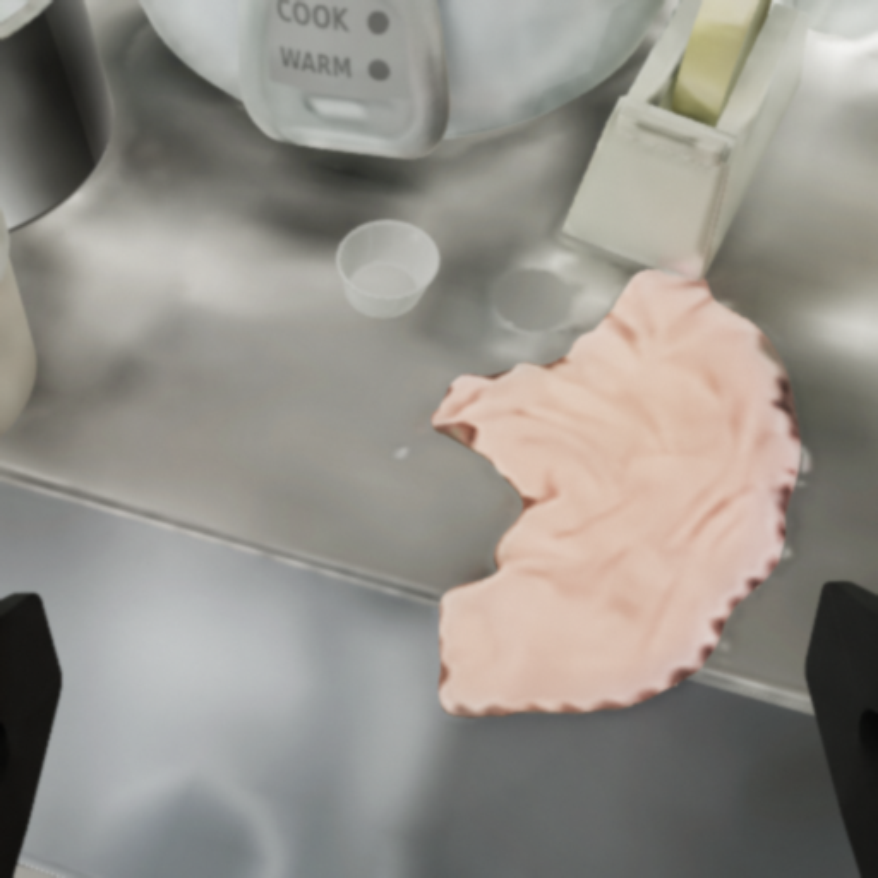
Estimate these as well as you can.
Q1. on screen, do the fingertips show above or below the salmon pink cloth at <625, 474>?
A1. below

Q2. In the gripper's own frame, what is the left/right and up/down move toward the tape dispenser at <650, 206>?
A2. right by 0.111 metres; down by 0.072 metres

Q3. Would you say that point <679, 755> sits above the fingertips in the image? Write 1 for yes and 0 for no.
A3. 0

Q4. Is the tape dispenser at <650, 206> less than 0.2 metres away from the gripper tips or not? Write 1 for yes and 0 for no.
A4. 0

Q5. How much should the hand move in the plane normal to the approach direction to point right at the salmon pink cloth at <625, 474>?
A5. right by 0.089 metres; down by 0.165 metres

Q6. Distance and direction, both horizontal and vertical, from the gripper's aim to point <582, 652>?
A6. right by 0.061 metres; down by 0.203 metres

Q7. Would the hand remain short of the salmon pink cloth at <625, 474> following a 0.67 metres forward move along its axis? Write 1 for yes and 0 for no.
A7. 0

